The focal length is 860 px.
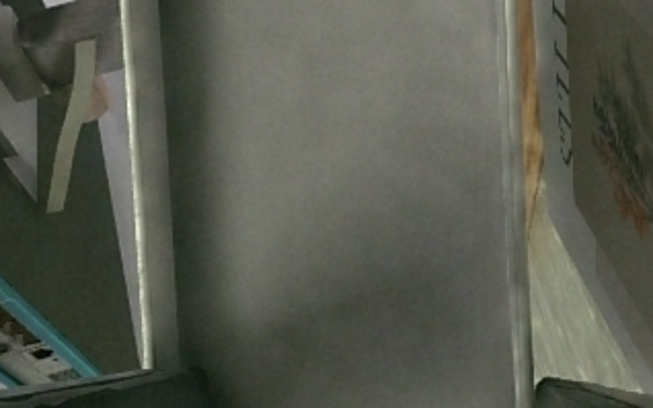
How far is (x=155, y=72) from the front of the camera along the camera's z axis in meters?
0.10

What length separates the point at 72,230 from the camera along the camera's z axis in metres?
0.54

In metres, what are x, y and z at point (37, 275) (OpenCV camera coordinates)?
(-0.141, 0.037, 0.449)

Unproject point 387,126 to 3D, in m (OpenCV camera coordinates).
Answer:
(0.007, -0.009, 0.097)

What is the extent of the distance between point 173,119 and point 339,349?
0.105 feet

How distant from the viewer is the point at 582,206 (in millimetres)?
281

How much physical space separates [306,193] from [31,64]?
39.3cm

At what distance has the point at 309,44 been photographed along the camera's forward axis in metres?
0.10

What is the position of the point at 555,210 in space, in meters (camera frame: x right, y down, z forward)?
(0.088, 0.002, 0.321)

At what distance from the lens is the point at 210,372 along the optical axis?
101 mm

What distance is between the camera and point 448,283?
0.316 feet

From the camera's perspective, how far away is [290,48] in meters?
0.10

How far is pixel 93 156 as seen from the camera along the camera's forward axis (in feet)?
2.15

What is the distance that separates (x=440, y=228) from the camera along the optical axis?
96 millimetres
